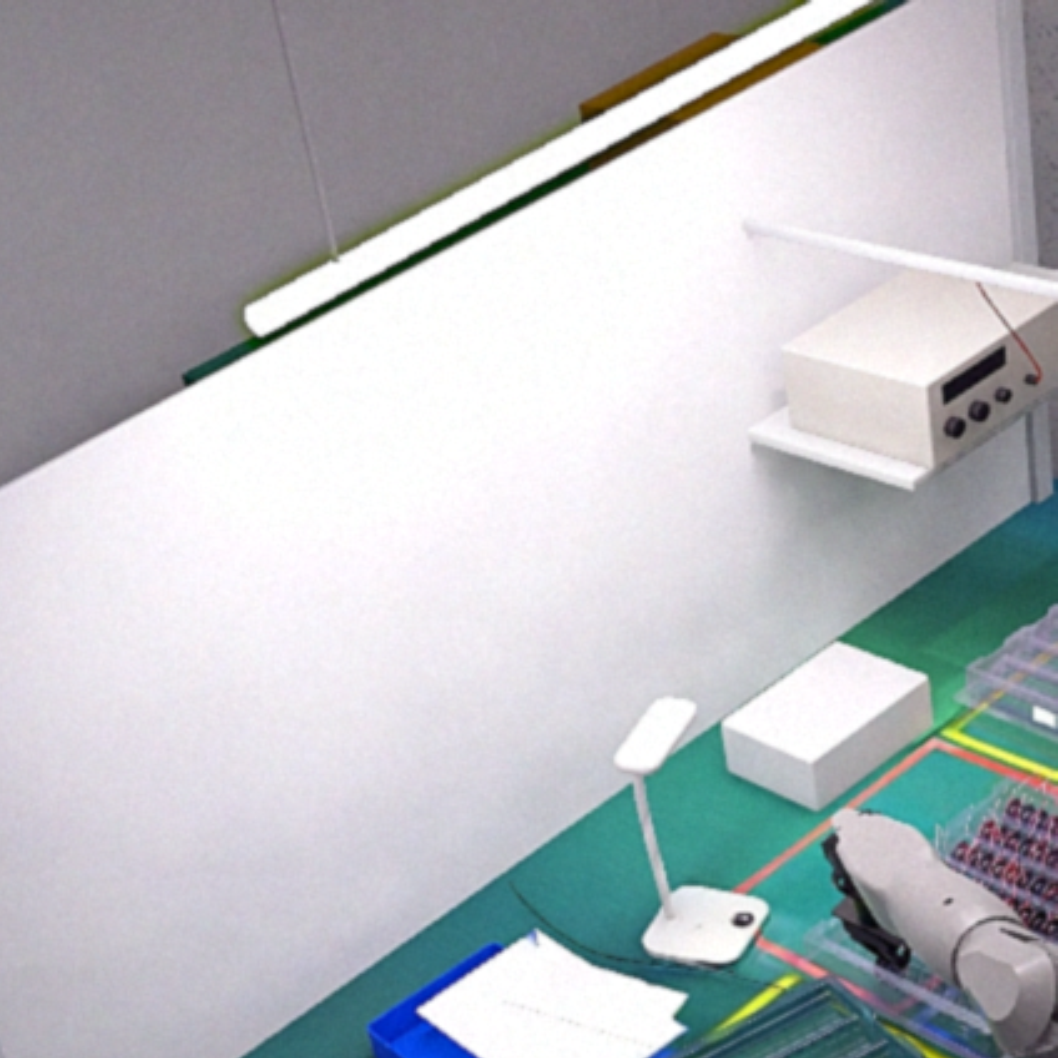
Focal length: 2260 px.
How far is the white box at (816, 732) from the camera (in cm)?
321.5
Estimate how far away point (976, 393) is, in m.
2.999
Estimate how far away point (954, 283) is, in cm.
315.8
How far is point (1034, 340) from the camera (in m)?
3.041
